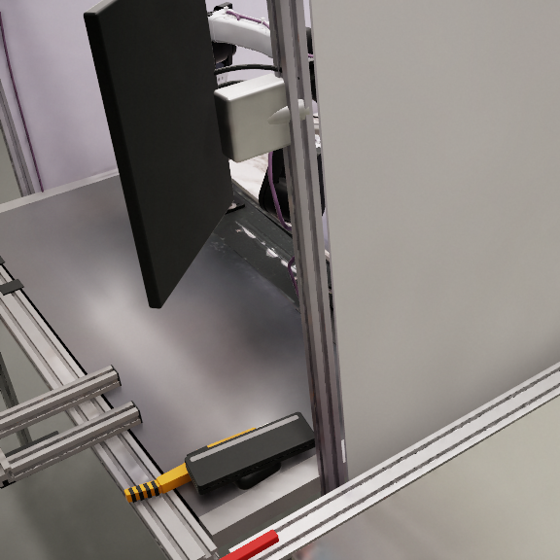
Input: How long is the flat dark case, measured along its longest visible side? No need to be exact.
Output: I make the flat dark case about 0.2 m.
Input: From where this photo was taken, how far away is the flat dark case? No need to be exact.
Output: I'd say 1.3 m.
